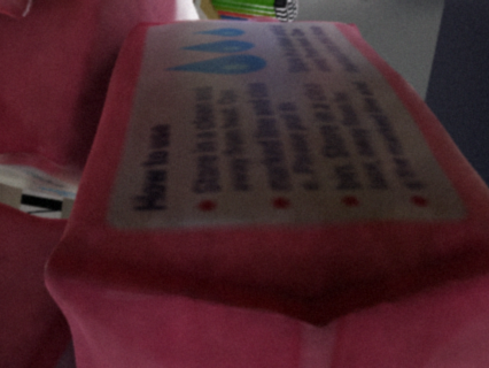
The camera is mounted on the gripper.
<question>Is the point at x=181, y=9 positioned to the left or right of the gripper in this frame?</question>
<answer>left</answer>
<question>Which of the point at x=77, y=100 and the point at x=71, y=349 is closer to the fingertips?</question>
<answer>the point at x=71, y=349</answer>
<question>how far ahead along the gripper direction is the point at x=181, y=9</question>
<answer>0.157 m</answer>
